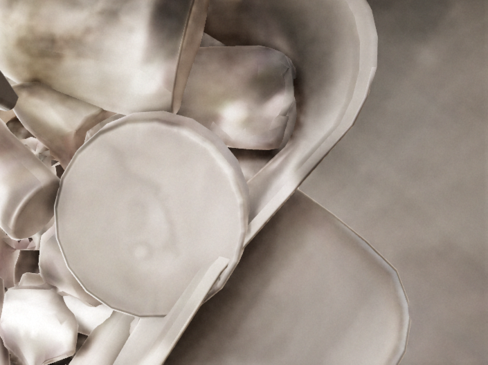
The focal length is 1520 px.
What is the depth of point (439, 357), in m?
0.833
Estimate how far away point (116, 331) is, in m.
0.320
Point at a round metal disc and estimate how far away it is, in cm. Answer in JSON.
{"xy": [174, 191], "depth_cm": 30.4}
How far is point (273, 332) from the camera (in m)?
0.354
